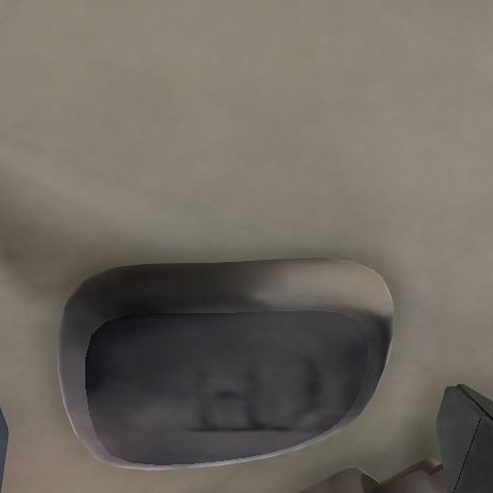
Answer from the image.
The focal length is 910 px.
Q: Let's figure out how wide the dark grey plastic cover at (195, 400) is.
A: It measures about 5.6 cm.
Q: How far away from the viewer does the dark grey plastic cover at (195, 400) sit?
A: The depth is 15.7 cm.
